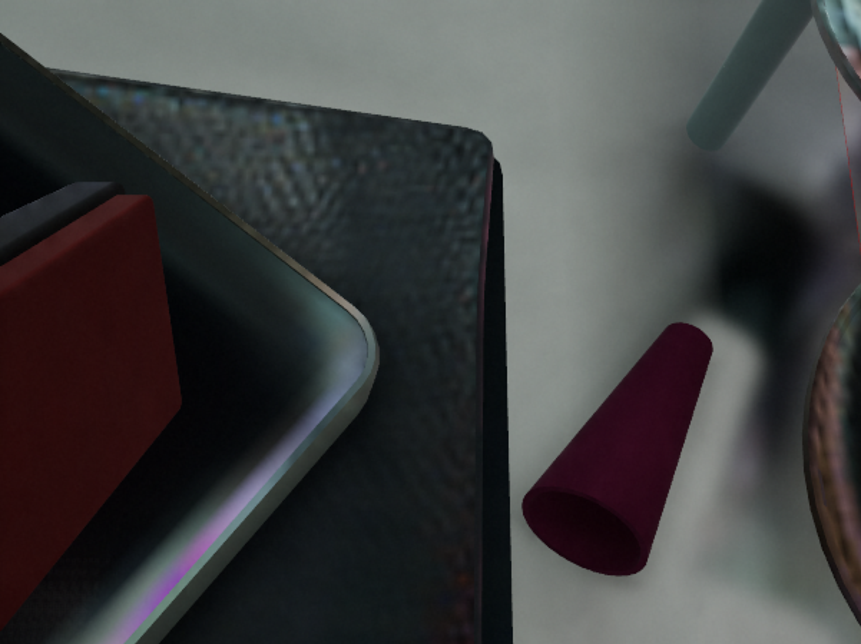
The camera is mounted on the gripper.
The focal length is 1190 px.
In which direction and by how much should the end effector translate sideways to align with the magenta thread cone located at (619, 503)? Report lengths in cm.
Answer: Roughly 1.2 centimeters to the right.
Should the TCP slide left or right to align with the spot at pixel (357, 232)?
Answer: Going by the photo, left.
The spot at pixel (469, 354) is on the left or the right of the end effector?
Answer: Left, no doubt.
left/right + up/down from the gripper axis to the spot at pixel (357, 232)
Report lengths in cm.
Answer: Move 3.9 centimeters to the left and 1.6 centimeters down.
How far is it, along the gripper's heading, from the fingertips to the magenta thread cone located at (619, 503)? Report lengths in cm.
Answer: About 24.6 centimeters.
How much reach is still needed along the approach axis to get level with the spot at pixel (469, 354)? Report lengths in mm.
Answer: 64 millimeters more.
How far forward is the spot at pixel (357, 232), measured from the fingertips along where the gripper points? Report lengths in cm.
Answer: 7.3 centimeters more.
